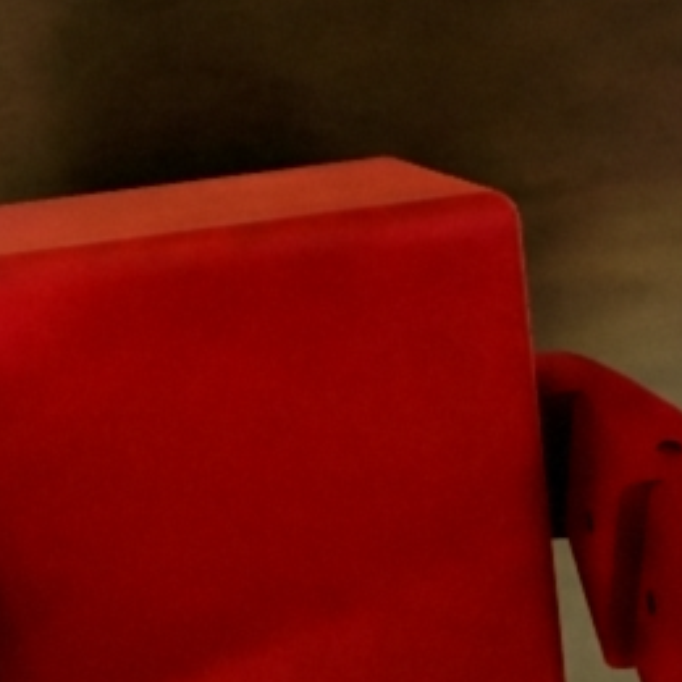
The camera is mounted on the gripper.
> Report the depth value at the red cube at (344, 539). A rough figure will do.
4 inches
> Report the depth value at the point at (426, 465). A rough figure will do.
4 inches
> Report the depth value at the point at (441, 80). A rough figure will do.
5 inches
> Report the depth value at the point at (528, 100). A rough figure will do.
5 inches
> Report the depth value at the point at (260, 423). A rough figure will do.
4 inches
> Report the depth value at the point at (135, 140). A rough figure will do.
5 inches
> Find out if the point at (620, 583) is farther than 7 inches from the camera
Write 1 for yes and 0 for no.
0
